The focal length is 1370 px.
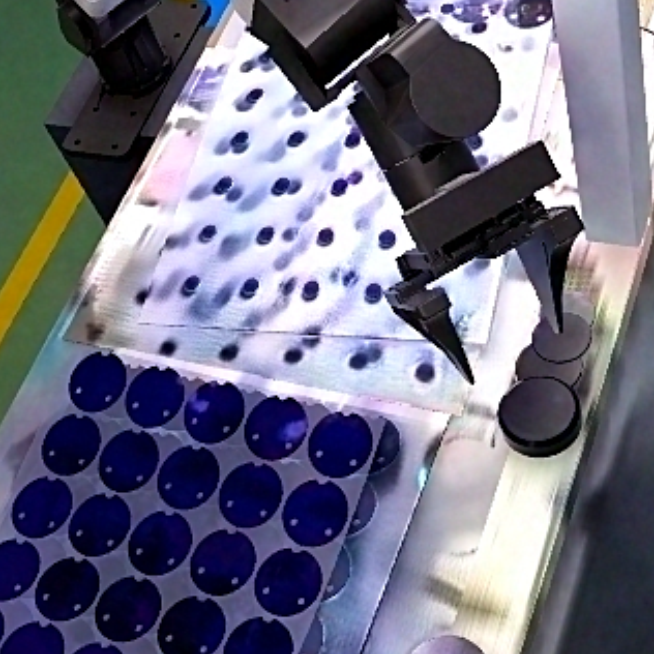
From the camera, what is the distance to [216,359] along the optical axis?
106.6 centimetres

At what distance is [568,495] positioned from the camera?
92.8cm

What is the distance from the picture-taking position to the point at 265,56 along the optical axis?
1.23 meters

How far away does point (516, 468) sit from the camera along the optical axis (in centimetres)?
94.9

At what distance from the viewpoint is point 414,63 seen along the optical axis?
77.3 centimetres

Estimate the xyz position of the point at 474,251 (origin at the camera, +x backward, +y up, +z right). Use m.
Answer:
(-0.836, 0.046, 0.091)

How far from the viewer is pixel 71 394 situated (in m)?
1.05

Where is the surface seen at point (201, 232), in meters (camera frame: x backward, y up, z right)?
(-1.135, 0.078, -0.103)

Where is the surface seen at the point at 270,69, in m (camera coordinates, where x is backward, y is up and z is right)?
(-1.225, 0.231, -0.051)

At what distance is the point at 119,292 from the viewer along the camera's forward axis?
1.13 metres

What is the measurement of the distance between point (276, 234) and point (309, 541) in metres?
0.28

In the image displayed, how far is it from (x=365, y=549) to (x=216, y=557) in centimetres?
10.5

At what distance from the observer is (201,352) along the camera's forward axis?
3.521 feet

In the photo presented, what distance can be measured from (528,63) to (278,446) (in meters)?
0.41

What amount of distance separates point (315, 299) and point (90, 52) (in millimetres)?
328

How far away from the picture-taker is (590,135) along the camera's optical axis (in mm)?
945
